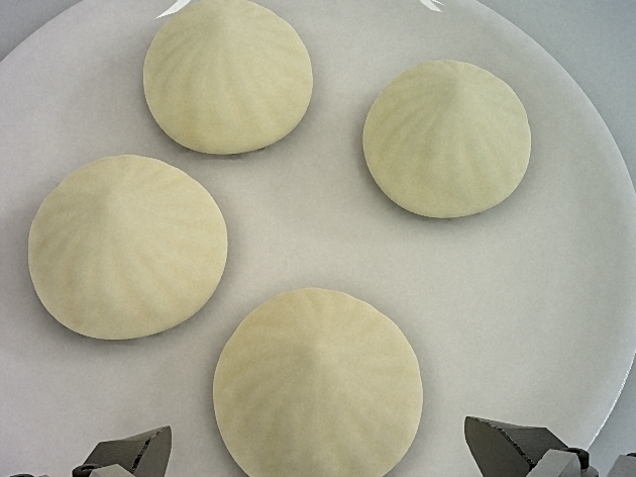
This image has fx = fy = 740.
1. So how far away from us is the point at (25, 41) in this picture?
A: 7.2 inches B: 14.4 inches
B
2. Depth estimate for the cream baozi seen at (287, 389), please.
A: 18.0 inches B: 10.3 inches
B
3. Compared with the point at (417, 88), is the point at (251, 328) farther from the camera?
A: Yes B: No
B
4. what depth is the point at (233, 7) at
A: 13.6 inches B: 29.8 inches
A
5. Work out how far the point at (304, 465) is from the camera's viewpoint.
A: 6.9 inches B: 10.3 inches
B
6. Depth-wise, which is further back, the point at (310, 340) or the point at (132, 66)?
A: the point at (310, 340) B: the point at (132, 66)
B
